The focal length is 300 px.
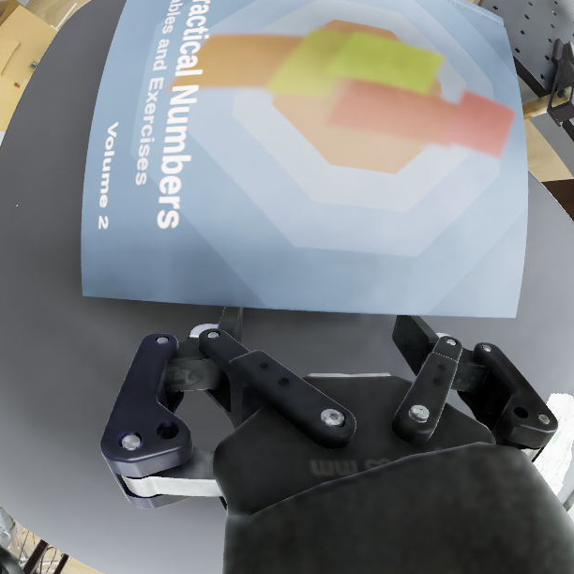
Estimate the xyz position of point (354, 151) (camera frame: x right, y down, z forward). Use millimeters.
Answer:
(30, -59, 121)

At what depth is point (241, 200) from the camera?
0.401 ft

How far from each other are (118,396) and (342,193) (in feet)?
0.372

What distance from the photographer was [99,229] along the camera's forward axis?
0.121m

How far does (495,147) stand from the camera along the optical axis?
4.79 inches

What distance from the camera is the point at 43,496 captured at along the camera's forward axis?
21.0 centimetres

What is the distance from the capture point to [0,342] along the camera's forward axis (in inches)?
6.82

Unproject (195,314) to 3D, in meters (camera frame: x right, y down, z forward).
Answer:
(-0.055, 0.017, 0.176)

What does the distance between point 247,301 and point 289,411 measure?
64 mm

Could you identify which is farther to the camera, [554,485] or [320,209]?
[554,485]

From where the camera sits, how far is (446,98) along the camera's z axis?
0.383ft

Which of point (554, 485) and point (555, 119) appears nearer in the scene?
point (555, 119)

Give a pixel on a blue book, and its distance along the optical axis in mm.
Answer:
[372,168], 122 mm

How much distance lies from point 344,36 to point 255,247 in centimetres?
11.5

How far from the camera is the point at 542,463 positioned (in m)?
0.213

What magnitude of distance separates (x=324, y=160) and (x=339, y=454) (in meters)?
0.110

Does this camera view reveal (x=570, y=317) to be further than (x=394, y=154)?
Yes

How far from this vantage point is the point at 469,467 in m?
0.033
